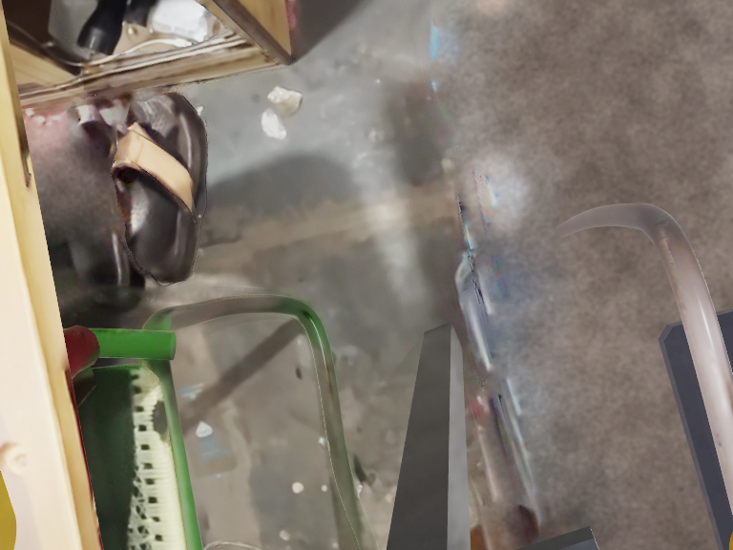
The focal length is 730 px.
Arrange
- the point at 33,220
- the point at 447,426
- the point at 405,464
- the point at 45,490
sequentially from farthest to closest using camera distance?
the point at 447,426 > the point at 405,464 > the point at 33,220 > the point at 45,490

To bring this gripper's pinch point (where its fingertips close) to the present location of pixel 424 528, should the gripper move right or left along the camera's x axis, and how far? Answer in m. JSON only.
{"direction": "right", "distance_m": 0.037}

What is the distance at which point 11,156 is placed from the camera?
0.40 m

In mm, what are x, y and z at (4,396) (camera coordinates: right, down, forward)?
(-190, 64, 383)

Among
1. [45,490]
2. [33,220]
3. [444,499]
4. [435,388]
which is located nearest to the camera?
[45,490]

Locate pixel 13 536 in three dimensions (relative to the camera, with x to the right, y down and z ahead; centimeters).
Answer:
(-4.8, 3.6, 10.0)

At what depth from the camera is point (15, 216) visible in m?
0.39

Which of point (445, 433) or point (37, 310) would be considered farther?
point (445, 433)

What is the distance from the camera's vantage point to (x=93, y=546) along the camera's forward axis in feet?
1.32

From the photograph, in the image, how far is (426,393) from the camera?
2.493 ft

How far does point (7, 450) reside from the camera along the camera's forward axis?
15.09 inches

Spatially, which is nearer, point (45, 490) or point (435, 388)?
point (45, 490)

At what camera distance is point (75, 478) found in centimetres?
39.9

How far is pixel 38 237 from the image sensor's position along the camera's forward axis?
0.41 meters

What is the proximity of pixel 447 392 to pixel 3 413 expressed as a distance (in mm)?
445

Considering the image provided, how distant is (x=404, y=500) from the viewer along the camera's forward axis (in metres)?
0.53

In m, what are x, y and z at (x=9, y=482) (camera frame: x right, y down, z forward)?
(-0.187, 0.109, 0.383)

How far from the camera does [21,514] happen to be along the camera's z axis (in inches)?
15.06

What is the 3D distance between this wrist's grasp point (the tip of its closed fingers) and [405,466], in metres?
0.51

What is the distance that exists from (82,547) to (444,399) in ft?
1.30

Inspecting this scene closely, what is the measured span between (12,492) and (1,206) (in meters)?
0.15

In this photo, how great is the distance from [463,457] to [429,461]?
7.7cm

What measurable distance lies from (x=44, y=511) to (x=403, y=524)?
22.6 centimetres

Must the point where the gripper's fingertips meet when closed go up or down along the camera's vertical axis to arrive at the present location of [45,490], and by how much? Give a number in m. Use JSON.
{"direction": "down", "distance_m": 0.083}

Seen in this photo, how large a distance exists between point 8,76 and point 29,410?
0.18 metres

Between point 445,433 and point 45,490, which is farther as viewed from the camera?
point 445,433

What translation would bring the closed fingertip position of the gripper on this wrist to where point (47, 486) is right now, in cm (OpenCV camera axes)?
(-16.6, 8.1, 28.3)
